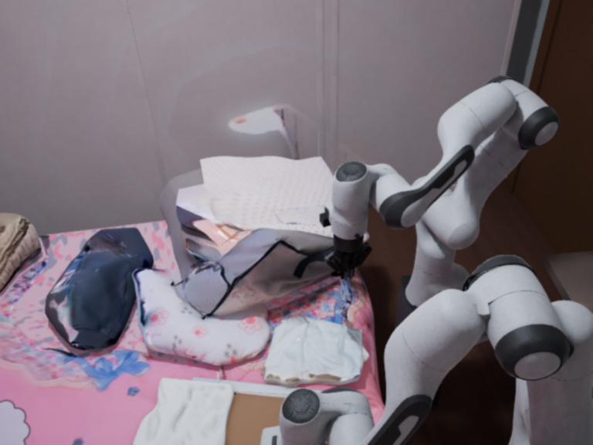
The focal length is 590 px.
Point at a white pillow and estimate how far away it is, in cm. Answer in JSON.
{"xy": [220, 344], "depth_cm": 168.5}
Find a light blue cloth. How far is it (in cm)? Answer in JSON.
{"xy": [343, 301], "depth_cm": 164.4}
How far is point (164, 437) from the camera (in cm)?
150.7
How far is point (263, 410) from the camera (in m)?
1.58
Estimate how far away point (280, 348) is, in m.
1.69
